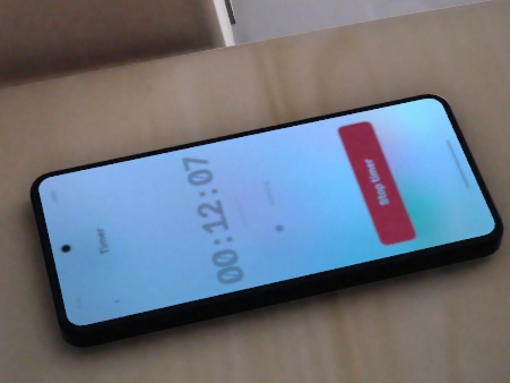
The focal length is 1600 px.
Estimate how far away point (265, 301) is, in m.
0.56
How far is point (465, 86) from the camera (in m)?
0.63
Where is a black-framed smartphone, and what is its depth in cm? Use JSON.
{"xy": [365, 188], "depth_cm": 58.5}
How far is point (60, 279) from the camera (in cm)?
56.0
